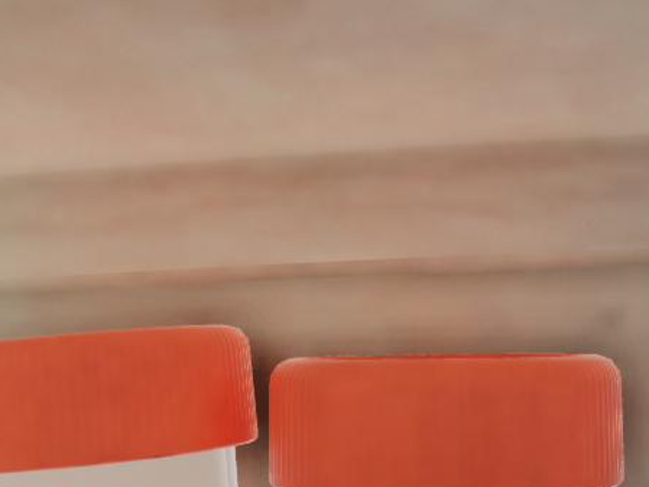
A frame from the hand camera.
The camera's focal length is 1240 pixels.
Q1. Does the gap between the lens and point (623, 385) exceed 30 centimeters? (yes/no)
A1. no

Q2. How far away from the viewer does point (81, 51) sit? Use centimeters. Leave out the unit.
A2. 10

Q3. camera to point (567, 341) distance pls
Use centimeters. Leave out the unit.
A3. 14

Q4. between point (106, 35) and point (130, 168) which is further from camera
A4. point (130, 168)

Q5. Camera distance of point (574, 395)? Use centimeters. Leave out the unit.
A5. 11

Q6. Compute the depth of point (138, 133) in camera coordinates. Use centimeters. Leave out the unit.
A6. 13

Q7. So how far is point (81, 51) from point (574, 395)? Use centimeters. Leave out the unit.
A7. 5

